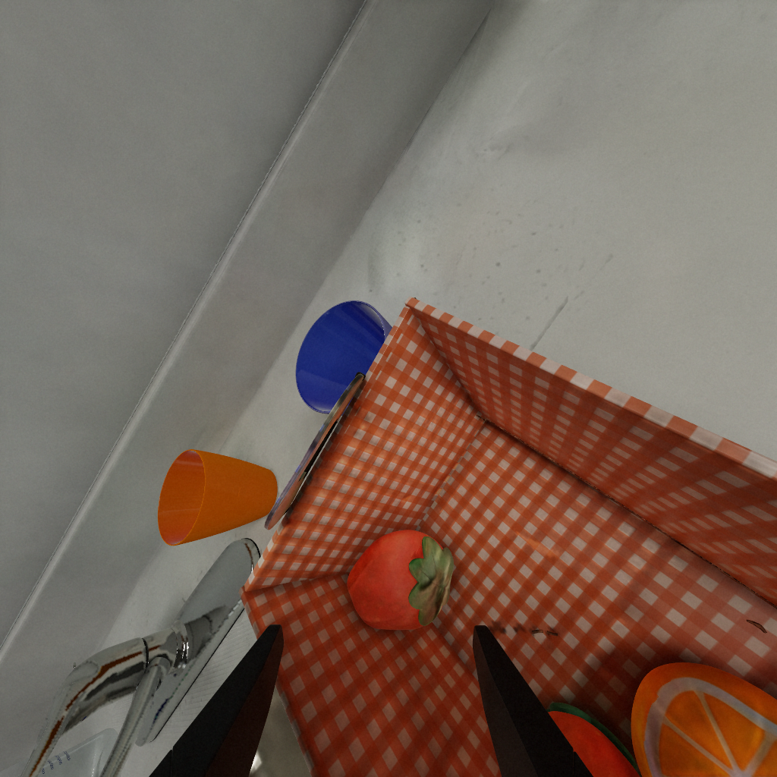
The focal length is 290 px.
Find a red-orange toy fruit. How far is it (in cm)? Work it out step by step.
Pixel: (402, 569)
Edges: (347, 579), (450, 579)
Span in the image = 450 - 347 = 103 px
Real span: about 5.9 cm
Distance = focal length * real span / span in the image = 290 * 5.9 / 103 = 16.6 cm
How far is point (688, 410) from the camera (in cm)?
15.3
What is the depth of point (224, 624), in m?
0.278
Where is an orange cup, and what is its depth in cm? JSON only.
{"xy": [196, 494], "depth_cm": 29.0}
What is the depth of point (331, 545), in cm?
17.2
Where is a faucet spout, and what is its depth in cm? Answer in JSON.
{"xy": [121, 752], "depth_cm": 20.1}
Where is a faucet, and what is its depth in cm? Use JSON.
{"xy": [104, 671], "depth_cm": 24.1}
